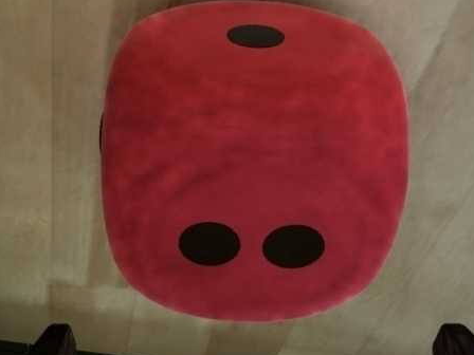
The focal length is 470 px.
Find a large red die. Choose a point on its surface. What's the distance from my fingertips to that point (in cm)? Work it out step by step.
Where the fingertips would meet: at (254, 337), depth: about 10.5 cm
Large red die: at (223, 144), depth: about 10.6 cm
Forward = object depth - fingertip depth = 10.6 - 10.5 = 0.1 cm
Right of the fingertips: about -0.7 cm
Down from the fingertips: about -4.3 cm
Total distance = sqrt(forward^2 + right^2 + down^2) = sqrt(0.1^2 + (-0.7)^2 + (-4.3)^2) = 4.4 cm
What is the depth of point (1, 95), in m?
0.19
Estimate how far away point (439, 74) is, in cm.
18.3
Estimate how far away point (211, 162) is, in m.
0.11
